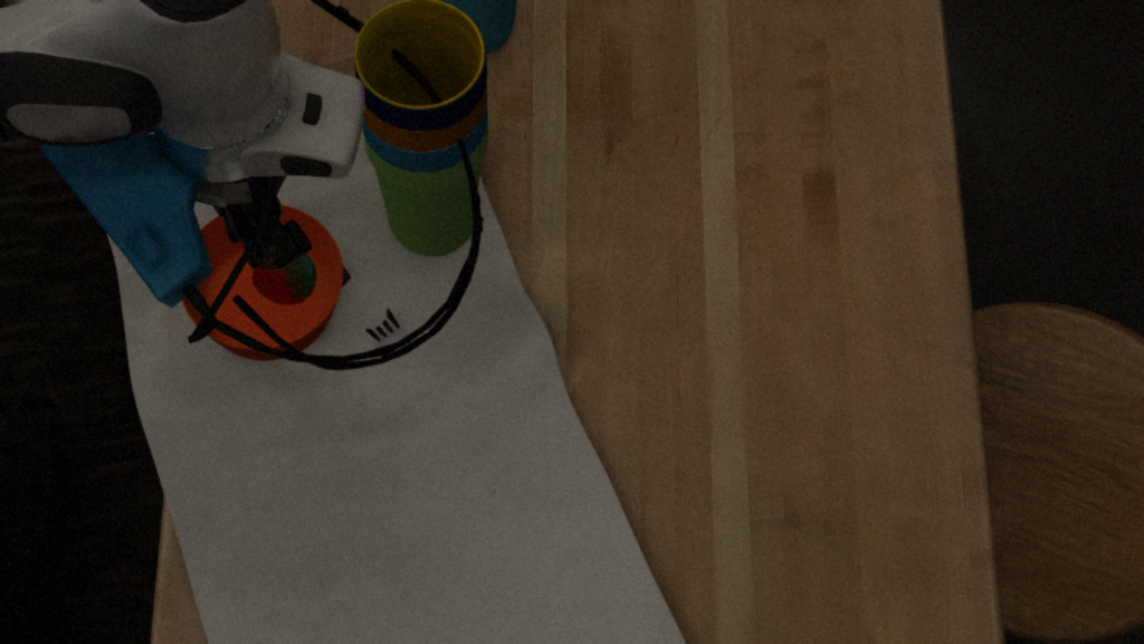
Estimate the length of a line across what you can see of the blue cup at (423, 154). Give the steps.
True size ~ 6.5 cm
Edges: (366, 140), (457, 163)
Apparent size = sqrt((457 - 366)**2 + (163 - 140)**2) = 94 px
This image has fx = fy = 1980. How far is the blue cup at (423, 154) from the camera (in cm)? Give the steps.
Distance from the camera = focal length * true size / apparent size = 1980 * 6.5 / 94 = 136.9 cm
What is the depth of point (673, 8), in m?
1.612
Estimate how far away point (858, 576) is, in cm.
141.2
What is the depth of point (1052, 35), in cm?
280.3
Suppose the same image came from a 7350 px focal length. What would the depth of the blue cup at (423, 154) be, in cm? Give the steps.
Distance from the camera = focal length * true size / apparent size = 7350 * 6.5 / 94 = 508.2 cm
